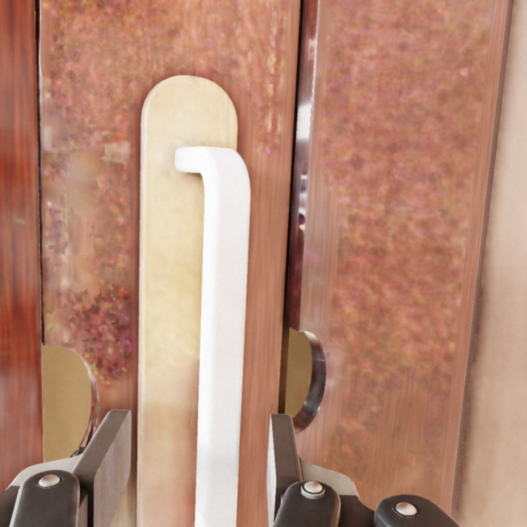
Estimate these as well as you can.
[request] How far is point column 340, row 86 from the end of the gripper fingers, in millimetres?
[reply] Approximately 124 mm
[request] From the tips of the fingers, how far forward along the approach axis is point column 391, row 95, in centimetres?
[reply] Approximately 4.9 cm
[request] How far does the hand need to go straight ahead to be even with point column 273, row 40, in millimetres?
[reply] Approximately 32 mm
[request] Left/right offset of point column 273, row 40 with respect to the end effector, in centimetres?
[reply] Right 2.3 cm
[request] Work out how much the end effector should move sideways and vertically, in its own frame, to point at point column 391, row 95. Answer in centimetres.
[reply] Right 6.6 cm and up 10.7 cm
